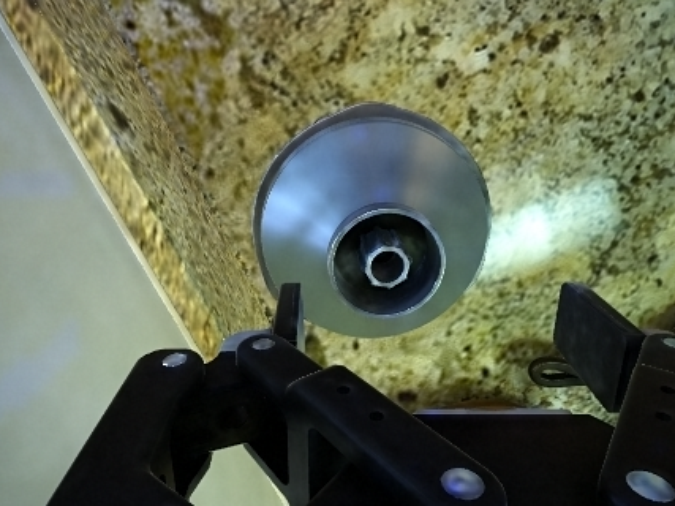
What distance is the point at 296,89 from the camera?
1.227 feet

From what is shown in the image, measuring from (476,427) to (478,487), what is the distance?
2.4cm

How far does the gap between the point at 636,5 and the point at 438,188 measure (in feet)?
0.776

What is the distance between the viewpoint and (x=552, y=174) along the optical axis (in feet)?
1.321

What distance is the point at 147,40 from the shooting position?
359mm

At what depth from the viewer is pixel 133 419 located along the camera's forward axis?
3.52 inches

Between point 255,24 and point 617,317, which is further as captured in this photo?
point 255,24

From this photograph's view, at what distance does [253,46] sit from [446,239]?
0.208 meters

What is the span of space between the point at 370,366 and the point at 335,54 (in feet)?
0.854

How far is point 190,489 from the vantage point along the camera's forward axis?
0.350ft

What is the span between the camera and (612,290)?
440 mm

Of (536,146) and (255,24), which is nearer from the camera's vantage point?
(255,24)

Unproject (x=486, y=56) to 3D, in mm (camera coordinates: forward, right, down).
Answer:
(370, 107, -141)

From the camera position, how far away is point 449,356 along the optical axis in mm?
458

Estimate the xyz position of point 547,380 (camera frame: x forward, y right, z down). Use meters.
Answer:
(0.432, 0.176, 0.106)

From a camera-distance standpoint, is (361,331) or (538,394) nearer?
(361,331)

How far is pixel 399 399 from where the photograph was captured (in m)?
0.472
